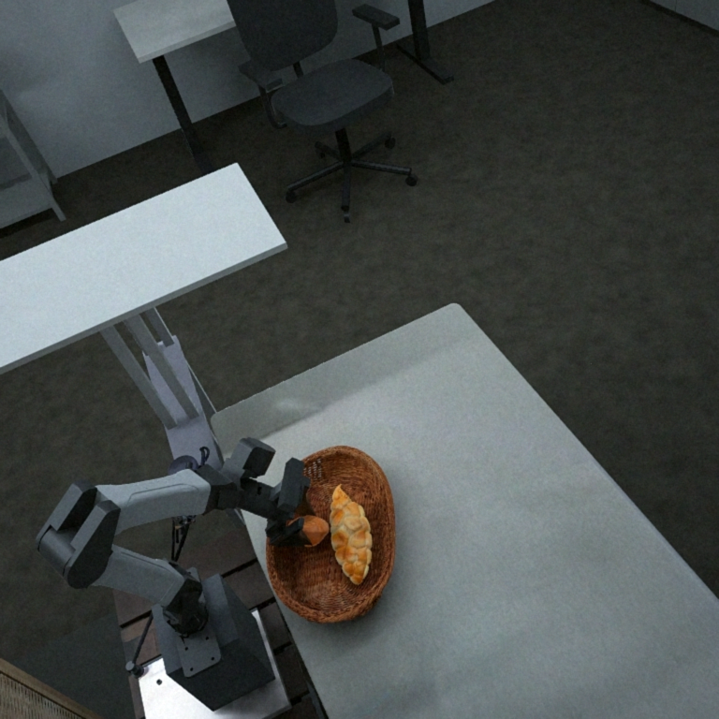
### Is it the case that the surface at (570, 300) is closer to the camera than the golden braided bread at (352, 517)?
No.

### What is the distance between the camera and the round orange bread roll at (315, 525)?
1.32m.

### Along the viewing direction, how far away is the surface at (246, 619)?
1.42m.

